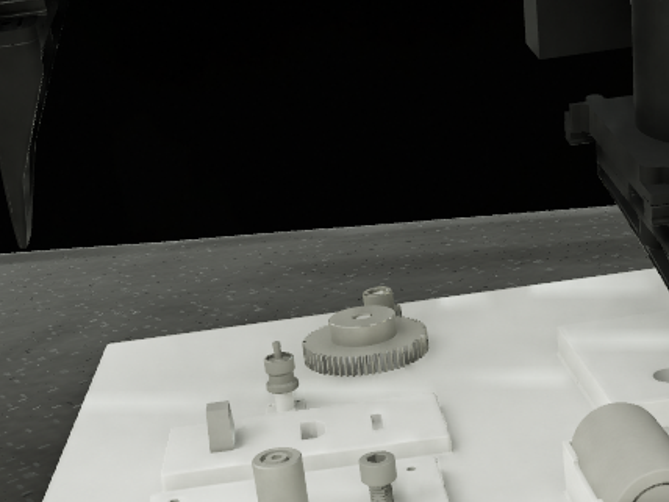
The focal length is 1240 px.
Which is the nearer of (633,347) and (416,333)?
(633,347)

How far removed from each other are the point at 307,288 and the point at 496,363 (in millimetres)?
215

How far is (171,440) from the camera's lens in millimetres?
527

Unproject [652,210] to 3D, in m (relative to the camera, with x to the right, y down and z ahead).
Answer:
(0.095, -0.012, 0.373)

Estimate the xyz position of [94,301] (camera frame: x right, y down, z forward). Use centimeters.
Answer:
(-15.7, 3.3, 81.4)

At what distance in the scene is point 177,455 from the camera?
51.0 centimetres

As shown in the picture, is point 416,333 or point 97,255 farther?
point 97,255

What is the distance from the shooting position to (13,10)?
43.1 centimetres

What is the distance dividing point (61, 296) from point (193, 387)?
0.25 m

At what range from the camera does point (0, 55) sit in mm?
431

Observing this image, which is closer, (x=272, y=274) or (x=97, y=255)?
(x=272, y=274)

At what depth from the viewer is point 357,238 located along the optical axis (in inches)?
34.48

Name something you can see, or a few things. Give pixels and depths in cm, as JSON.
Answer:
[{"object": "grey block", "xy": [219, 430], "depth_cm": 50.8}, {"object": "small grey fastener", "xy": [380, 471], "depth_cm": 43.1}, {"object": "large grey cylinder", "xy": [613, 458], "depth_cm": 40.6}, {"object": "large grey gear", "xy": [325, 344], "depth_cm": 61.7}]

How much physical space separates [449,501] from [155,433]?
16.9 cm

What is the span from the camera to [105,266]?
89.9 centimetres

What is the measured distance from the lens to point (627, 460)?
1.311 feet

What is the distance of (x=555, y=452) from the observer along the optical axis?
1.594 feet

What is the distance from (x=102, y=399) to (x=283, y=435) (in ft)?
0.44
